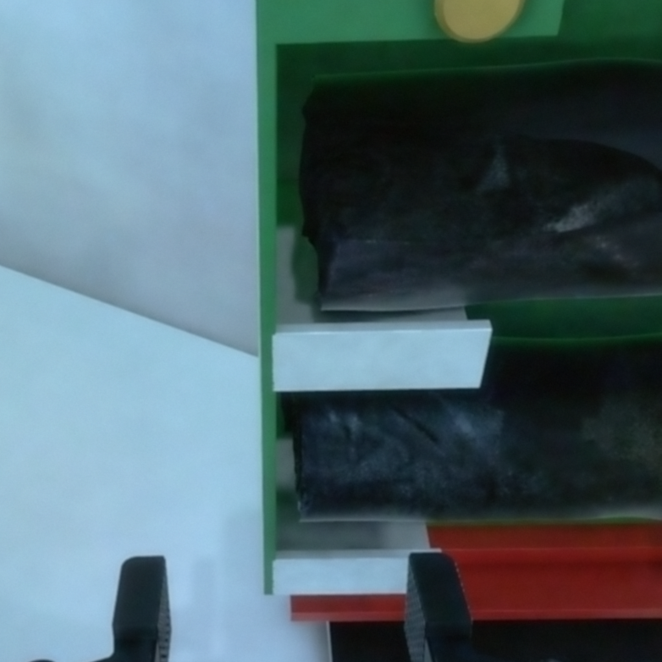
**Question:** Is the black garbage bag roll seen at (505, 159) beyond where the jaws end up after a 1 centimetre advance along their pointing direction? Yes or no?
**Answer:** yes

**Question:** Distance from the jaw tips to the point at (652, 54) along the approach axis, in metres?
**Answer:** approx. 0.090 metres

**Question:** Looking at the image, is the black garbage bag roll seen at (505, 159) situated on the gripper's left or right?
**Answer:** right

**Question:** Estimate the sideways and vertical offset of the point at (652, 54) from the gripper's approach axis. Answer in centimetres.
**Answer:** 8.6 centimetres right, 8.6 centimetres up

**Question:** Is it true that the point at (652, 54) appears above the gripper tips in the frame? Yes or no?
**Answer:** yes

